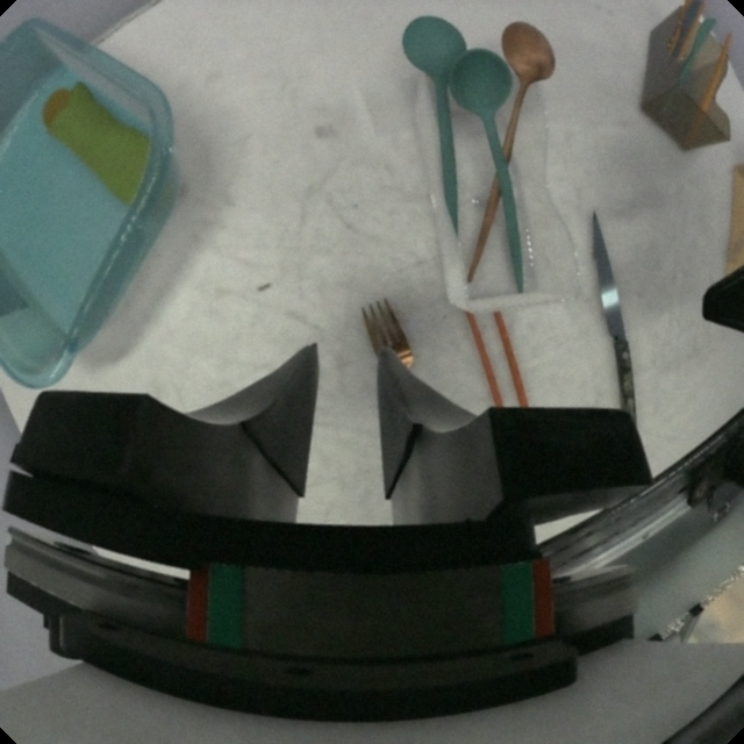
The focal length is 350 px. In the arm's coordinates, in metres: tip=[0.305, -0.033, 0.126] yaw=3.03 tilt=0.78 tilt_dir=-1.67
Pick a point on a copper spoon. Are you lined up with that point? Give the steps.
Copper spoon: at (517, 43)
Where the gripper would land if it went straight down: (356, 310)
Offset right in the image ≈ 0.097 m
Offset up in the image ≈ 0.191 m
Image right, in the arm's axes = (cos(yaw), sin(yaw)) = (cos(3.03), sin(3.03)) = (-0.994, 0.111)
Image up, in the arm's axes = (-sin(yaw), cos(yaw)) = (-0.111, -0.994)
Move = offset right × image right + offset up × image up = 0.097 × (-0.994, 0.111) + 0.191 × (-0.111, -0.994) = (-0.118, -0.179) m
New position = tip + move = (0.305, -0.033) + (-0.118, -0.179) = (0.187, -0.212) m
Distance to move = √((-0.118)² + (-0.179)²) = 0.214 m
Lined up (within 0.02 m)? 0.214 ≥ 0.02, so no
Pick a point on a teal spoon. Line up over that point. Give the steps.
Teal spoon: at (486, 74)
Where the gripper would land if it went straight down: (356, 310)
Offset right in the image ≈ 0.077 m
Offset up in the image ≈ 0.164 m
Image right, in the arm's axes = (cos(yaw), sin(yaw)) = (cos(3.03), sin(3.03)) = (-0.994, 0.111)
Image up, in the arm's axes = (-sin(yaw), cos(yaw)) = (-0.111, -0.994)
Move = offset right × image right + offset up × image up = 0.077 × (-0.994, 0.111) + 0.164 × (-0.111, -0.994) = (-0.095, -0.154) m
New position = tip + move = (0.305, -0.033) + (-0.095, -0.154) = (0.210, -0.187) m
Distance to move = √((-0.095)² + (-0.154)²) = 0.181 m
Lined up before moving (within 0.02 m)? 0.181 ≥ 0.02, so no
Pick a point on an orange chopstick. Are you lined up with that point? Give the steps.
Orange chopstick: at (491, 383)
Where the gripper would land if it went straight down: (356, 310)
Offset right in the image ≈ 0.107 m
Offset up in the image ≈ -0.052 m
Image right, in the arm's axes = (cos(yaw), sin(yaw)) = (cos(3.03), sin(3.03)) = (-0.994, 0.111)
Image up, in the arm's axes = (-sin(yaw), cos(yaw)) = (-0.111, -0.994)
Move = offset right × image right + offset up × image up = 0.107 × (-0.994, 0.111) + (-0.052) × (-0.111, -0.994) = (-0.101, 0.064) m
New position = tip + move = (0.305, -0.033) + (-0.101, 0.064) = (0.204, 0.031) m
Distance to move = √((-0.101)² + 0.064²) = 0.120 m
Lined up (within 0.02 m)? 0.120 ≥ 0.02, so no
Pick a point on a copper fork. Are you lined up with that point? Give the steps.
Copper fork: at (405, 356)
Where the gripper would land if it went straight down: (356, 310)
Offset right in the image ≈ 0.038 m
Offset up in the image ≈ -0.033 m
Image right, in the arm's axes = (cos(yaw), sin(yaw)) = (cos(3.03), sin(3.03)) = (-0.994, 0.111)
Image up, in the arm's axes = (-sin(yaw), cos(yaw)) = (-0.111, -0.994)
Move = offset right × image right + offset up × image up = 0.038 × (-0.994, 0.111) + (-0.033) × (-0.111, -0.994) = (-0.034, 0.037) m
New position = tip + move = (0.305, -0.033) + (-0.034, 0.037) = (0.271, 0.004) m
Distance to move = √((-0.034)² + 0.037²) = 0.050 m
Lined up (within 0.02 m)? 0.050 ≥ 0.02, so no
